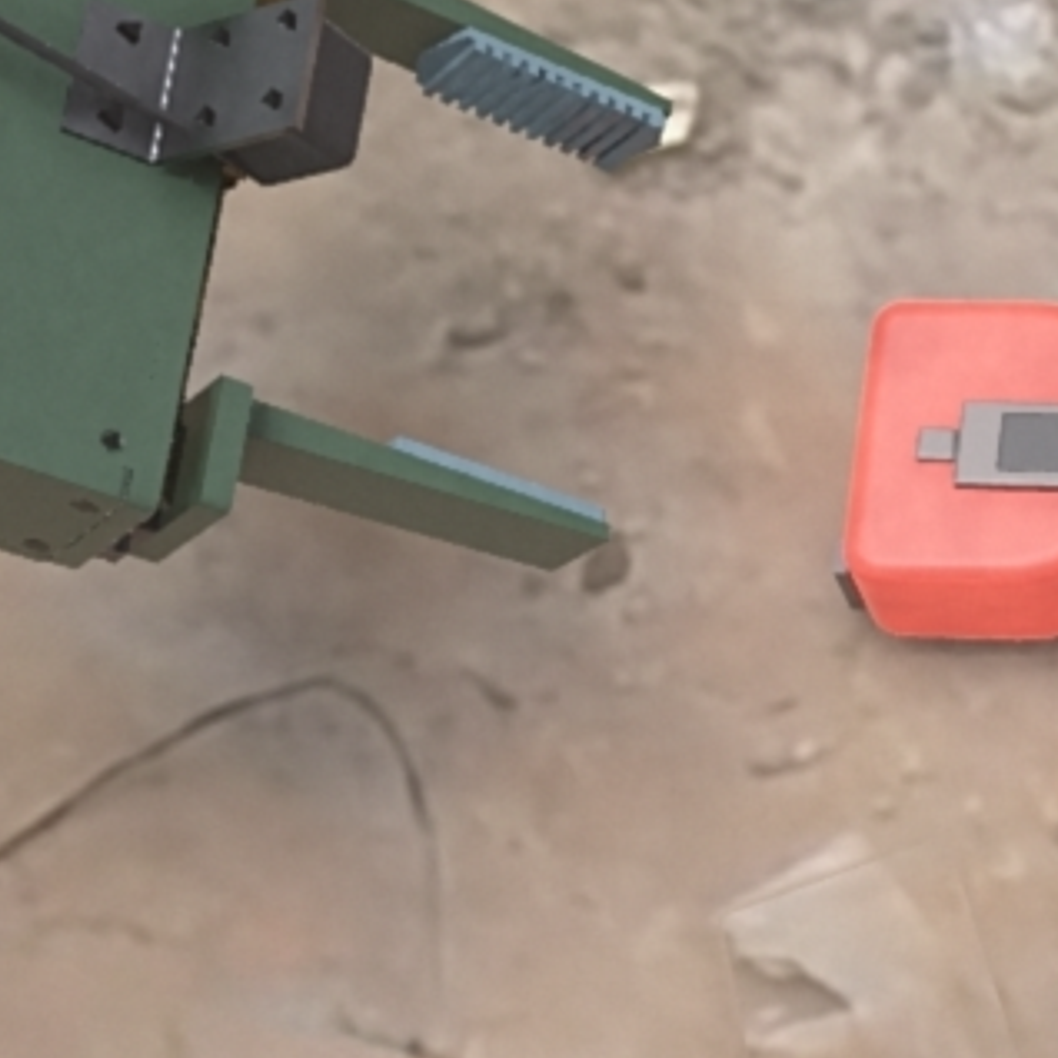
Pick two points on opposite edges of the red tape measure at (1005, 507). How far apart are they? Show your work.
True size ≈ 7.2 cm
Endpoints: (1002, 638), (1011, 303)
Size in the image = √((1011 - 1002)² + (638 - 303)²) = 335 px
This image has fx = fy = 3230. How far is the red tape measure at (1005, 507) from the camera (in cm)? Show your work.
Depth = focal length × true size / size in the image = 3230 × 7.2 / 335 = 69.4 cm
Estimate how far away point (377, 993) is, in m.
0.705
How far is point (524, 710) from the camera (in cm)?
71.9
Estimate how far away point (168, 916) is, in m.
0.719
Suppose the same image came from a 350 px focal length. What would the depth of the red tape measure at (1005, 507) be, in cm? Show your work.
Depth = focal length × true size / size in the image = 350 × 7.2 / 335 = 7.5 cm
